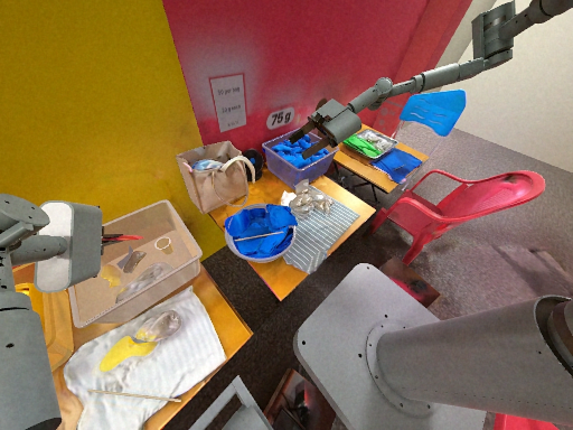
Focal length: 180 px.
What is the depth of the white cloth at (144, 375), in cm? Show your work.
Physical span ≈ 24.9 cm
Edge pixels: (118, 327), (162, 407)
Span in the image = sqrt((162 - 118)^2 + (407 - 327)^2) = 91 px
Depth = focal length * physical span / span in the image = 180 * 24.9 / 91 = 49.3 cm
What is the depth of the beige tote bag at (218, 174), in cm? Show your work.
Physical span ≈ 25.2 cm
Edge pixels: (208, 144), (229, 204)
Span in the image = sqrt((229 - 208)^2 + (204 - 144)^2) = 64 px
Depth = focal length * physical span / span in the image = 180 * 25.2 / 64 = 70.9 cm
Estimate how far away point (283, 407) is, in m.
0.66
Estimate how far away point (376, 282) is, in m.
0.82
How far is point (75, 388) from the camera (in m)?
0.45
